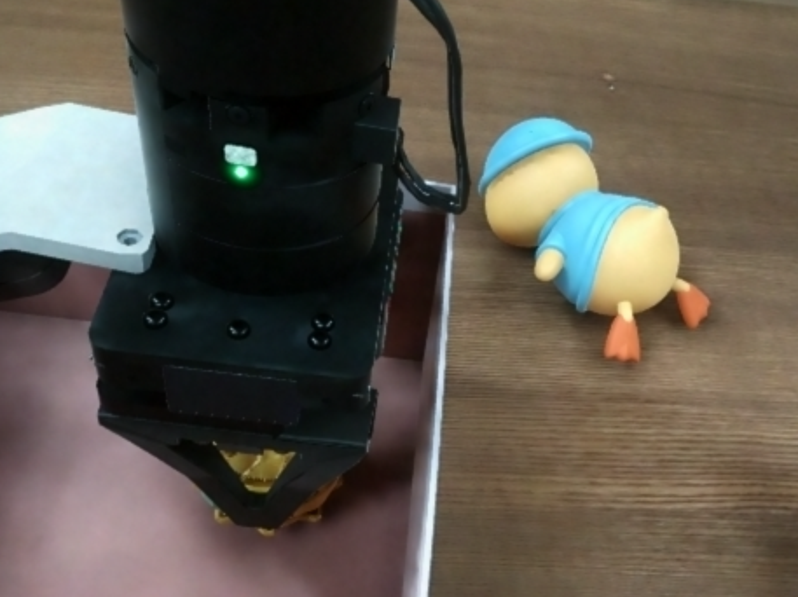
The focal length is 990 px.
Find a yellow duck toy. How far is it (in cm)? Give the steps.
Position in the image: (536, 157)
Opposite edges: (503, 135), (654, 303)
Size in pixels = √((654 - 503)² + (303 - 135)²) = 226 px
Physical size ≈ 10.0 cm
Distance = focal length × physical size / size in pixels = 990 × 10.0 / 226 = 43.8 cm
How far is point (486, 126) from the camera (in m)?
0.515
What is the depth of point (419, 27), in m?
0.564
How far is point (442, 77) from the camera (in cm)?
53.6
